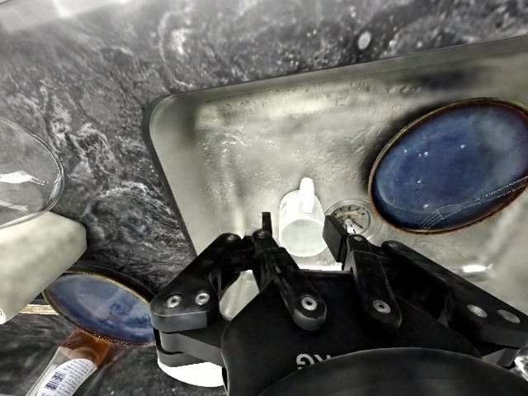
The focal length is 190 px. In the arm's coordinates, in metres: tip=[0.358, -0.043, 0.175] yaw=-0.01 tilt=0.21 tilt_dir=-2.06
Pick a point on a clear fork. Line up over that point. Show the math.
Clear fork: at (502, 191)
Going straight down, the gripper lands at: (292, 158)
Gap right in the picture: about 0.318 m
Gap up in the picture: about -0.018 m
Picture right, in the arm's axes = (cos(yaw), sin(yaw)) = (cos(-0.01), sin(-0.01)) = (1.000, -0.010)
Picture up, in the arm's axes = (-sin(yaw), cos(yaw)) = (0.010, 1.000)
Move = gap right * picture right + gap up * picture up = 0.318 * (1.000, -0.010) + (-0.018) * (0.010, 1.000) = (0.318, -0.021) m
New position = tip + move = (0.358, -0.043) + (0.318, -0.021) = (0.676, -0.064) m
Distance to move = sqrt(0.318^2 + (-0.021)^2) = 0.319 m
Lined up already (within 0.02 m)? 0.319 >= 0.02, so no
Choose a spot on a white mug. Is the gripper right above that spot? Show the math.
White mug: at (295, 215)
Going straight down, the gripper lands at: (292, 158)
Gap right in the picture: about 0.011 m
Gap up in the picture: about -0.064 m
Picture right, in the arm's axes = (cos(yaw), sin(yaw)) = (cos(-0.01), sin(-0.01)) = (1.000, -0.010)
Picture up, in the arm's axes = (-sin(yaw), cos(yaw)) = (0.010, 1.000)
Move = gap right * picture right + gap up * picture up = 0.011 * (1.000, -0.010) + (-0.064) * (0.010, 1.000) = (0.010, -0.064) m
New position = tip + move = (0.358, -0.043) + (0.010, -0.064) = (0.368, -0.107) m
Distance to move = sqrt(0.010^2 + (-0.064)^2) = 0.065 m
Lined up (within 0.02 m)? 0.065 >= 0.02, so no
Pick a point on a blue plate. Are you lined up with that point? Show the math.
Blue plate: at (446, 154)
Going straight down, the gripper lands at: (292, 158)
Gap right in the picture: about 0.231 m
Gap up in the picture: about 0.028 m
Picture right, in the arm's axes = (cos(yaw), sin(yaw)) = (cos(-0.01), sin(-0.01)) = (1.000, -0.010)
Picture up, in the arm's axes = (-sin(yaw), cos(yaw)) = (0.010, 1.000)
Move = gap right * picture right + gap up * picture up = 0.231 * (1.000, -0.010) + 0.028 * (0.010, 1.000) = (0.231, 0.026) m
New position = tip + move = (0.358, -0.043) + (0.231, 0.026) = (0.589, -0.017) m
Distance to move = sqrt(0.231^2 + 0.026^2) = 0.232 m
Lined up (within 0.02 m)? 0.232 >= 0.02, so no
